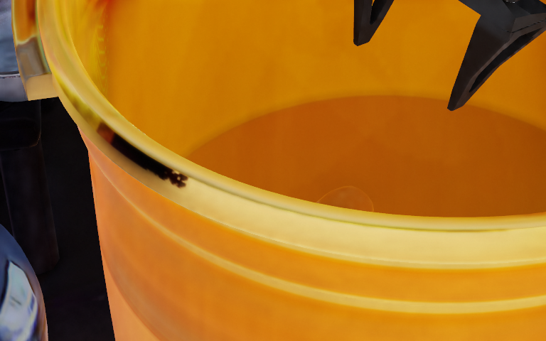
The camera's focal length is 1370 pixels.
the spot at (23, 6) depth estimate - 757 mm
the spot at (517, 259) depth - 622 mm
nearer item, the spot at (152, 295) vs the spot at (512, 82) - The spot at (152, 295)
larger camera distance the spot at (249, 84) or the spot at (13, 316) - The spot at (249, 84)
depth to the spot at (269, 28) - 1023 mm
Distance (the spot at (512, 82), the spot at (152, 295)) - 401 mm
